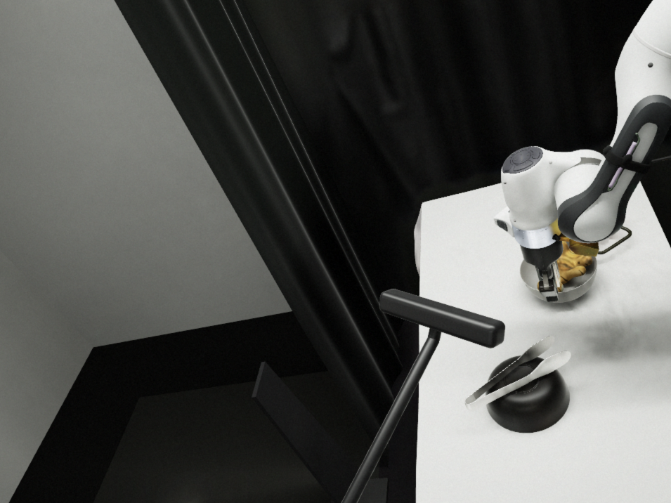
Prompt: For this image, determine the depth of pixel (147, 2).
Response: 127 centimetres

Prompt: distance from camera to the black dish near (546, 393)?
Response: 118 centimetres

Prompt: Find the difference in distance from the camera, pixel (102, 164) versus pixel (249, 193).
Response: 95 centimetres

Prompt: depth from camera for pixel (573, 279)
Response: 143 centimetres

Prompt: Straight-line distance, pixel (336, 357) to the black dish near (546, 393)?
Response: 80 centimetres

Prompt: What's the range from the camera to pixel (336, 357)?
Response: 187 centimetres

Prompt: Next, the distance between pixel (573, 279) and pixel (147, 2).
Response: 113 centimetres

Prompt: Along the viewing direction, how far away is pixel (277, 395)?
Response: 166 centimetres

